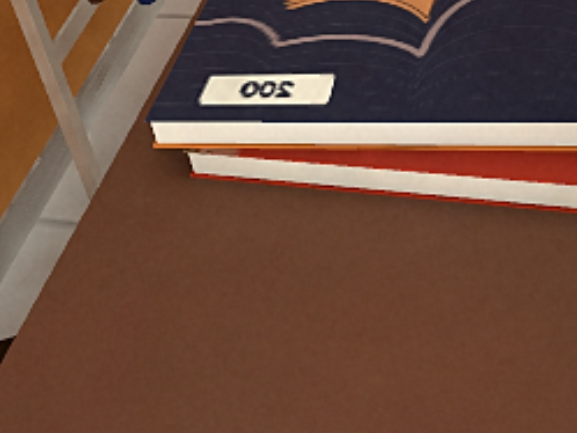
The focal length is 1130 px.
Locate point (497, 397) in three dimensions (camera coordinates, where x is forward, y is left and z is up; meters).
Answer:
(0.526, -0.094, -0.083)

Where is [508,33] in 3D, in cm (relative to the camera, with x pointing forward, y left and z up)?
(63.9, -12.0, 10.0)

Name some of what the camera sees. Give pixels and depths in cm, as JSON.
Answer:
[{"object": "spiral notebook", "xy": [348, 33], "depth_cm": 66.3}, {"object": "red ledger", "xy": [564, 184], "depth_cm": 58.5}]

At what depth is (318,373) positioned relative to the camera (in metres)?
0.549

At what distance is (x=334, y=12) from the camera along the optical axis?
68.0 cm

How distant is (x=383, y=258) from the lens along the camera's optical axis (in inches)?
23.45

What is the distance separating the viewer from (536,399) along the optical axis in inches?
20.55

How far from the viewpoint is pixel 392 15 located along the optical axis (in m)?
0.669

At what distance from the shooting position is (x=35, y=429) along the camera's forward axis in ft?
1.806

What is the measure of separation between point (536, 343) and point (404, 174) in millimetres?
121

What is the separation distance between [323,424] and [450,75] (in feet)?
0.687

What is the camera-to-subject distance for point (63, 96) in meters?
1.646

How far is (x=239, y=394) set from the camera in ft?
1.796
